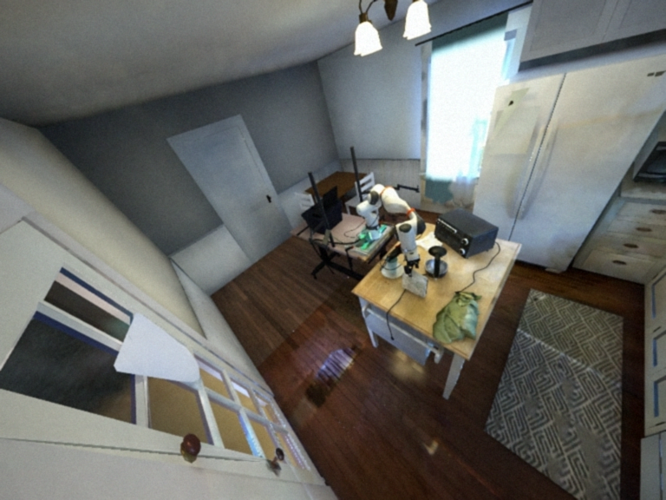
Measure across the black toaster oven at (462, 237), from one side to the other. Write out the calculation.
Physical size ≈ 30.4 cm
Edge pixels: (455, 250), (474, 215)
Apparent size = √((474 - 455)² + (250 - 215)²) = 40 px
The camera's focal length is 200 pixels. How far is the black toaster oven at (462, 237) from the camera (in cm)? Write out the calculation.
Distance = focal length × physical size / apparent size = 200 × 30.4 / 40 = 152.0 cm
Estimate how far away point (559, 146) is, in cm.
161.2
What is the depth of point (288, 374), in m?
2.10
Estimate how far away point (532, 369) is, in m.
1.64
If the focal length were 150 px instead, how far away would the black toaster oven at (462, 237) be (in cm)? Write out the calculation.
Distance = focal length × physical size / apparent size = 150 × 30.4 / 40 = 114.0 cm
